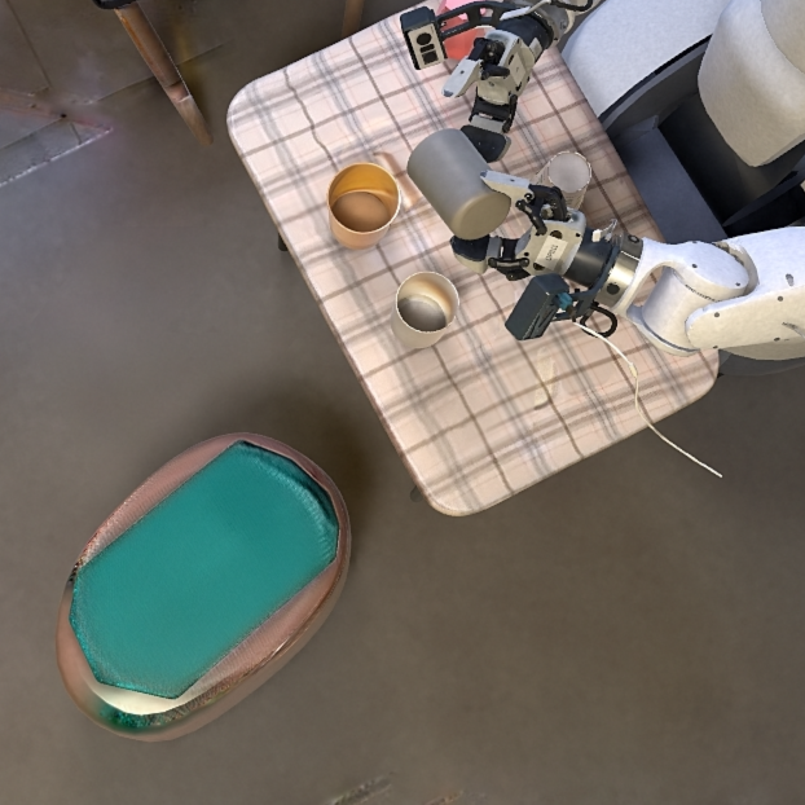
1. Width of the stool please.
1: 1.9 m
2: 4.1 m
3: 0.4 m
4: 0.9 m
3
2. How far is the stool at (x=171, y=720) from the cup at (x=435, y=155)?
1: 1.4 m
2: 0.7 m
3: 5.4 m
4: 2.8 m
2
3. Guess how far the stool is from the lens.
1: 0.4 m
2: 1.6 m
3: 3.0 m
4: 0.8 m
2
